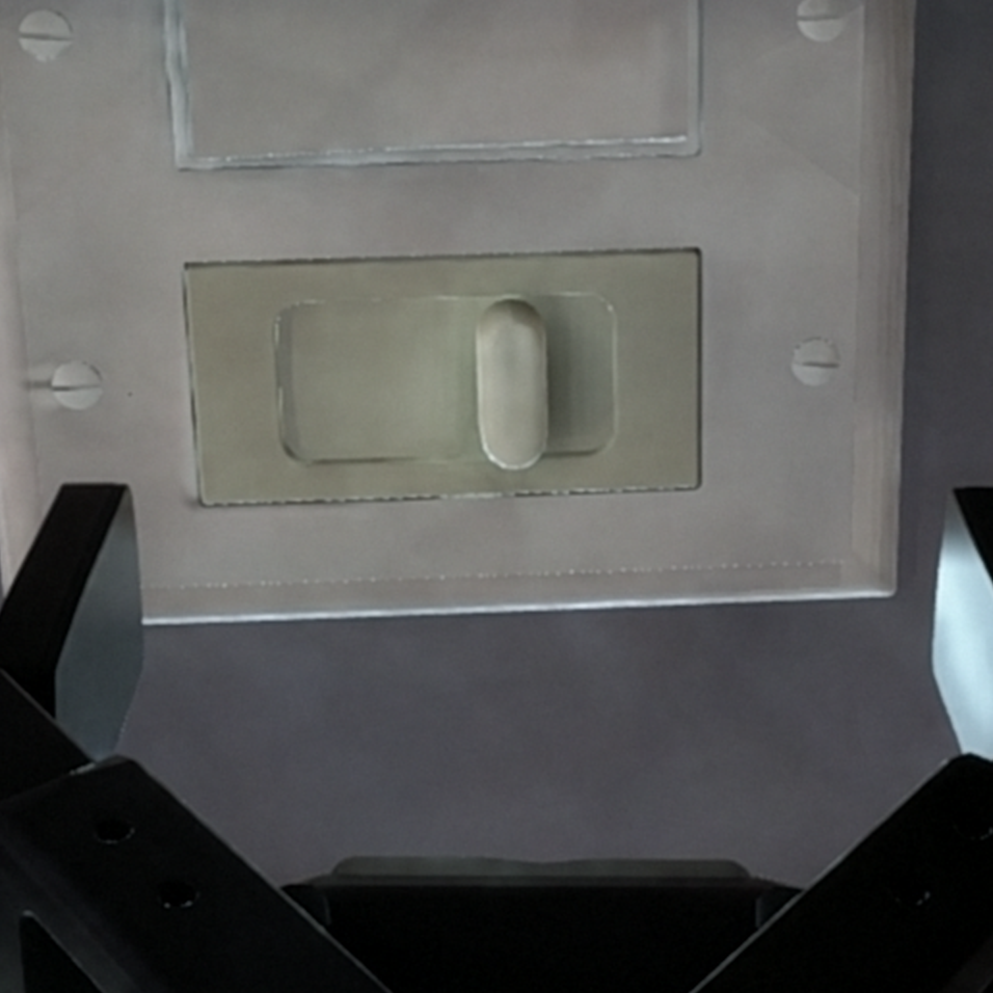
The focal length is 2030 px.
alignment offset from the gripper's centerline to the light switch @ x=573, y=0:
right: 0.4 centimetres; up: 4.6 centimetres
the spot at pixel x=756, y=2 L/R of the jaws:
right
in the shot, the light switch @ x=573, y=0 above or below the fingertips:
above
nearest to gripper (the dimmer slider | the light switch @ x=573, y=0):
the dimmer slider
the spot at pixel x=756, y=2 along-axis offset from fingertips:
5.2 centimetres
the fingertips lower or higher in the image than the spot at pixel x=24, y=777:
higher
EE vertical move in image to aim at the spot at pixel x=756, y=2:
up
